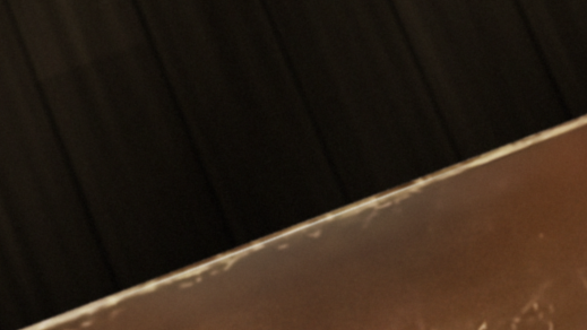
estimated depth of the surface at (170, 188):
1.62 m
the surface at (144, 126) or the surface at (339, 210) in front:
The surface at (339, 210)
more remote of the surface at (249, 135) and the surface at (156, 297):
The surface at (249, 135)
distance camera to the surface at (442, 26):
1.68 m
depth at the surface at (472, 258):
0.86 m
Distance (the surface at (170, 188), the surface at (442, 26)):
0.32 m
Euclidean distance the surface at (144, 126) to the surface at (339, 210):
0.79 m
